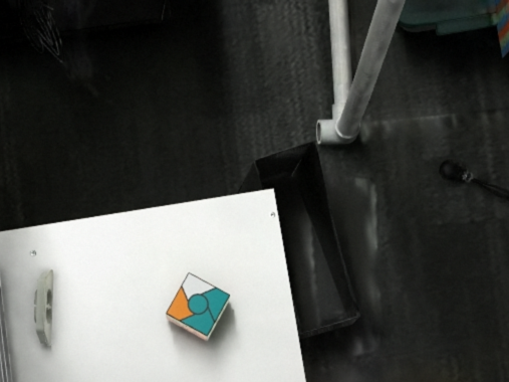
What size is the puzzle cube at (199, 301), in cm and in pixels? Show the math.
Actual size ≈ 6.5 cm
Edges: (185, 328), (210, 283)
Size in the image = √((210 − 185)² + (328 − 283)²) = 51 px
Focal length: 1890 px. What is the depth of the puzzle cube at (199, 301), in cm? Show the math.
Depth = focal length × actual size / size in the image = 1890 × 6.5 / 51 = 240.9 cm
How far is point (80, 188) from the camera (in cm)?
315.2
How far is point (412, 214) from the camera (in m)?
3.168
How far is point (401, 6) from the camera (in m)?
2.353
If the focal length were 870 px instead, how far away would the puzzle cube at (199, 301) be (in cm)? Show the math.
Depth = focal length × actual size / size in the image = 870 × 6.5 / 51 = 110.9 cm
